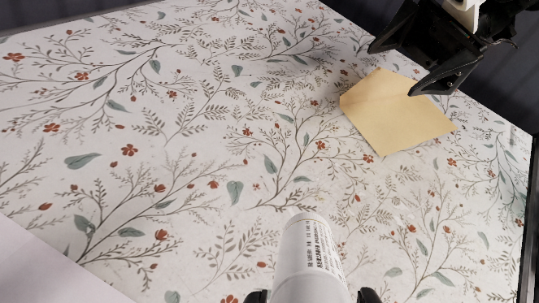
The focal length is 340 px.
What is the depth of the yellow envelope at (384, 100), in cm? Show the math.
Physical size ≈ 14.7 cm
Opposite edges: (365, 77), (419, 143)
Apparent size = sqrt((419 - 365)^2 + (143 - 77)^2) = 85 px
Depth = focal length * physical size / apparent size = 340 * 14.7 / 85 = 58.8 cm
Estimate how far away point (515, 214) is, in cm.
53.0
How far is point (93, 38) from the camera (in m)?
0.478
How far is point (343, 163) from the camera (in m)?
0.479
